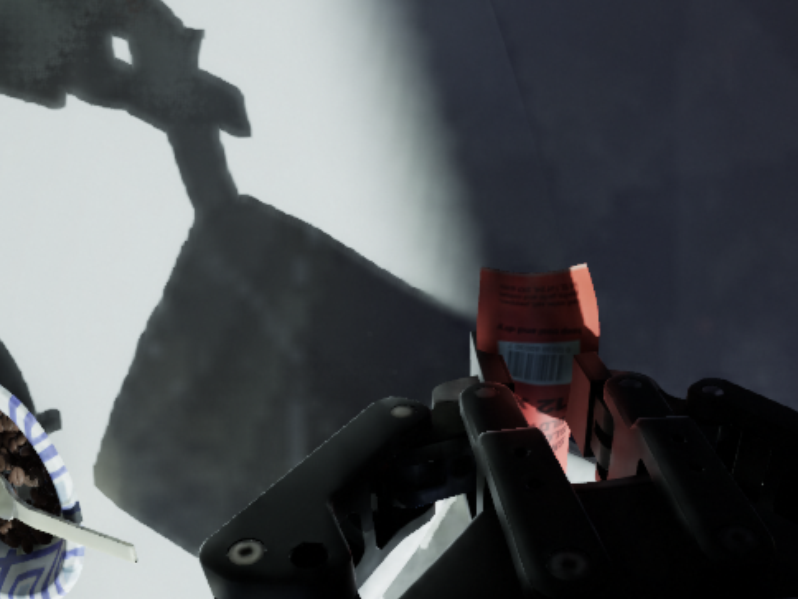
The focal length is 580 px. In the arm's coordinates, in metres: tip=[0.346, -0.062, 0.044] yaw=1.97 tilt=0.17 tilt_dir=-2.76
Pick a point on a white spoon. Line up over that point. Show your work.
White spoon: at (0, 490)
Spot straight below the gripper: (481, 308)
Offset right in the picture ≈ -0.284 m
Offset up in the picture ≈ -0.086 m
Picture right, in the arm's axes = (cos(yaw), sin(yaw)) = (cos(1.97), sin(1.97)) = (-0.389, 0.921)
Picture up, in the arm's axes = (-sin(yaw), cos(yaw)) = (-0.921, -0.389)
Move = offset right · picture right + offset up · picture up = -0.284 · (-0.389, 0.921) + (-0.086) · (-0.921, -0.389) = (0.190, -0.228) m
Target = tip + move = (0.346, -0.062) + (0.190, -0.228) = (0.536, -0.290) m
Length of the move = √(0.190² + (-0.228)²) = 0.297 m
Lined up before the move (within 0.02 m)? 0.297 ≥ 0.02, so no
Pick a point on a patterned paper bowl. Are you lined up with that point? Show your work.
Patterned paper bowl: at (48, 570)
Spot straight below the gripper: (481, 308)
Offset right in the picture ≈ -0.246 m
Offset up in the picture ≈ -0.126 m
Picture right, in the arm's axes = (cos(yaw), sin(yaw)) = (cos(1.97), sin(1.97)) = (-0.389, 0.921)
Picture up, in the arm's axes = (-sin(yaw), cos(yaw)) = (-0.921, -0.389)
Move = offset right · picture right + offset up · picture up = -0.246 · (-0.389, 0.921) + (-0.126) · (-0.921, -0.389) = (0.212, -0.178) m
Target = tip + move = (0.346, -0.062) + (0.212, -0.178) = (0.558, -0.240) m
Length of the move = √(0.212² + (-0.178)²) = 0.277 m
Lined up (within 0.02 m)? 0.277 ≥ 0.02, so no
